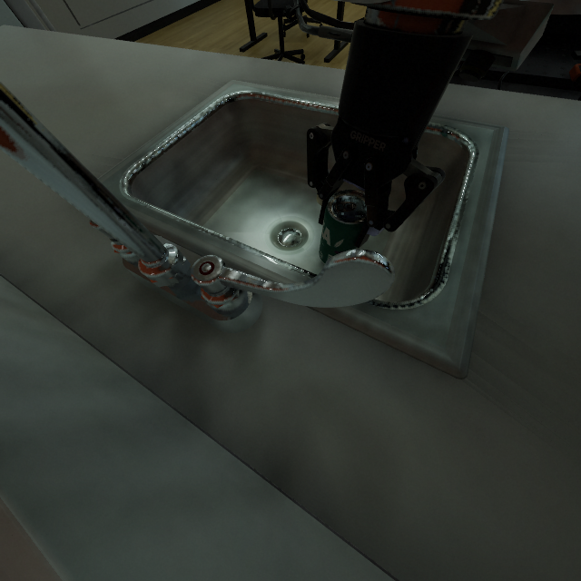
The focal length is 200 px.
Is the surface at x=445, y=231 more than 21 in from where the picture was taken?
No.
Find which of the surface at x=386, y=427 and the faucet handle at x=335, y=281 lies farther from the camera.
surface at x=386, y=427
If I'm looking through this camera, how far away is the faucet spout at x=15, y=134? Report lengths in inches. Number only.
2.8
